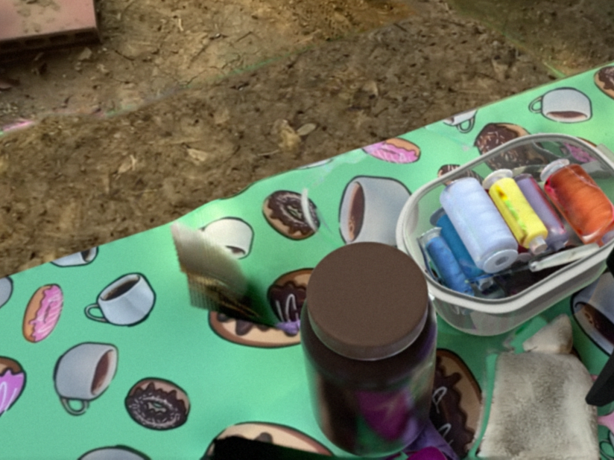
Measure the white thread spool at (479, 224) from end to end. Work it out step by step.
Actual size ≈ 6.7 cm
Edges: (454, 180), (504, 267)
Size in pixels = sqrt((504 - 454)^2 + (267 - 180)^2) = 100 px
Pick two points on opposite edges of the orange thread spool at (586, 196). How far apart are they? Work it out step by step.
Actual size ≈ 3.2 cm
Edges: (562, 215), (600, 186)
Size in pixels = sqrt((600 - 562)^2 + (215 - 186)^2) = 48 px
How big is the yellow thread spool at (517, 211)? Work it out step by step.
Actual size ≈ 6.5 cm
Edges: (492, 172), (543, 250)
Size in pixels = sqrt((543 - 492)^2 + (250 - 172)^2) = 93 px
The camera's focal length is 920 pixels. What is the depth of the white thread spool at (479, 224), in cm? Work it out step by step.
Distance = focal length * actual size / size in pixels = 920 * 6.7 / 100 = 61.6 cm
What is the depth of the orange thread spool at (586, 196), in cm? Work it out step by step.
Distance = focal length * actual size / size in pixels = 920 * 3.2 / 48 = 61.3 cm
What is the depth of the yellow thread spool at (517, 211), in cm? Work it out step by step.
Distance = focal length * actual size / size in pixels = 920 * 6.5 / 93 = 64.3 cm
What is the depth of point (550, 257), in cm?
60.8
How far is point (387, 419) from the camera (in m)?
0.526
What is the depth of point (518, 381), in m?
0.597
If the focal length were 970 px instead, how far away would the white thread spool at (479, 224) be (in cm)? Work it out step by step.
Distance = focal length * actual size / size in pixels = 970 * 6.7 / 100 = 65.0 cm
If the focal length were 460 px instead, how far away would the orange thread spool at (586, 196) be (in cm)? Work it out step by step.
Distance = focal length * actual size / size in pixels = 460 * 3.2 / 48 = 30.7 cm
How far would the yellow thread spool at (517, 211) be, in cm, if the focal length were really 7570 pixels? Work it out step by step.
Distance = focal length * actual size / size in pixels = 7570 * 6.5 / 93 = 529.1 cm
